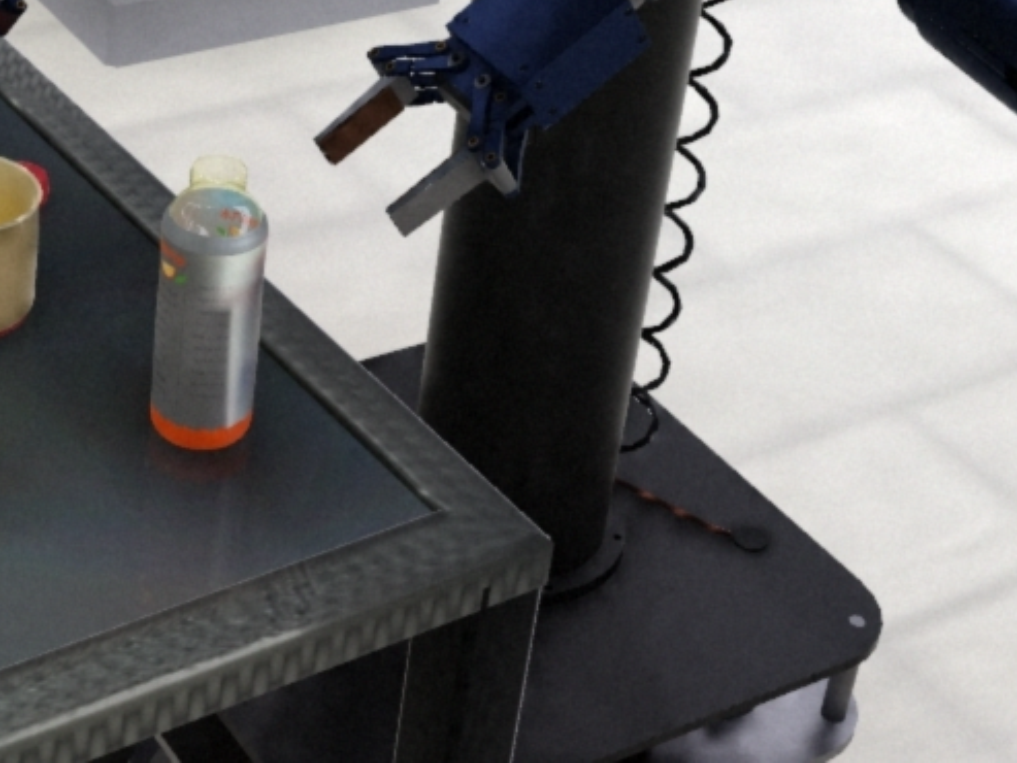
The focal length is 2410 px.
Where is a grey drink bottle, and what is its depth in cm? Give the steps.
Pixel: (197, 285)
Opposite edges: (200, 449), (219, 154)
Apparent span = sqrt((219 - 200)^2 + (449 - 154)^2) = 296 px
Physical span: about 17.3 cm
Depth = focal length * physical span / apparent span = 2410 * 17.3 / 296 = 140.9 cm
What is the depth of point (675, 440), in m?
2.04
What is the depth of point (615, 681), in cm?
177.4
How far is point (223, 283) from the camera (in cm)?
132.2
